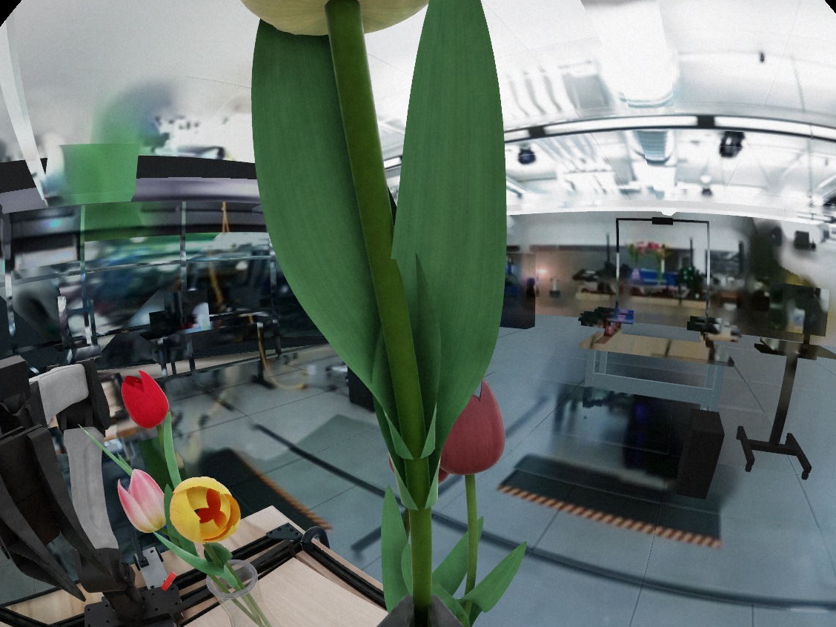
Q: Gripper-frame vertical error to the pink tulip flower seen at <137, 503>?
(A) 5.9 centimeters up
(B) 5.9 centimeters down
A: (B)
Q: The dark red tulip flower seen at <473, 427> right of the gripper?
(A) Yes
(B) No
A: (A)
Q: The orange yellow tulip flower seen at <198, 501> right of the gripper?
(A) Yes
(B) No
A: (B)
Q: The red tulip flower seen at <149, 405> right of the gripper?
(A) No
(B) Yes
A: (A)
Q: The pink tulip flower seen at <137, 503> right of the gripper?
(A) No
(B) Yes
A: (A)
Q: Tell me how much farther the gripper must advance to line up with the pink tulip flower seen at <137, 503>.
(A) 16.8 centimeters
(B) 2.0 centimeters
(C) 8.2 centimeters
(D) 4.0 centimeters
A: (C)
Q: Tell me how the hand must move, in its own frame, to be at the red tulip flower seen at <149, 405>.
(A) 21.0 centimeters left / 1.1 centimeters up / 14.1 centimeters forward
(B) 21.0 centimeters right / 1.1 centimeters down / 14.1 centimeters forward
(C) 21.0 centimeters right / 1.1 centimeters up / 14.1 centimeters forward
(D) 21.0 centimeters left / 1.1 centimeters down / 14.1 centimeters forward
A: (D)
